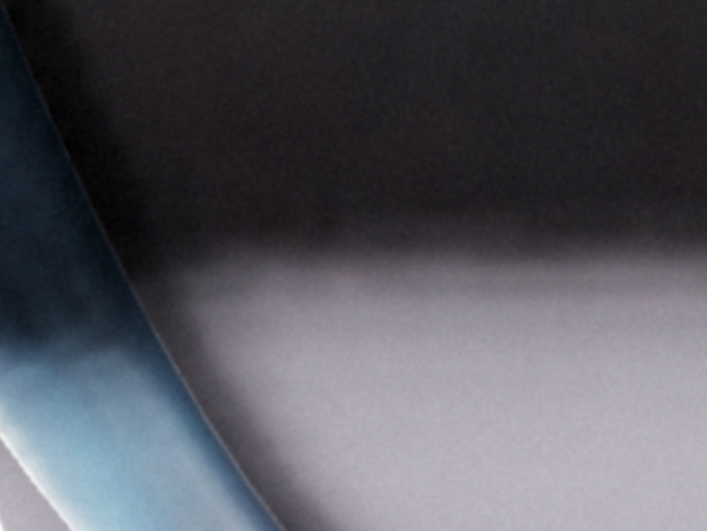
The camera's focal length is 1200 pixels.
point (x=217, y=203) z distance from camera (centimeters) ... 7.6
true distance point (x=184, y=494) to point (x=527, y=198) (centimeters) ... 3.0
point (x=285, y=158) z distance from camera (centimeters) ... 7.4
distance between point (x=470, y=313) and point (x=285, y=158) (centimeters) ... 1.7
viewer distance to point (x=184, y=494) (centimeters) ... 8.2
depth reading for point (x=593, y=287) (centimeters) ... 7.8
point (x=470, y=313) depth estimate (centimeters) ... 8.0
distance between point (x=593, y=287) and point (x=217, y=203) (centimeters) ... 2.5
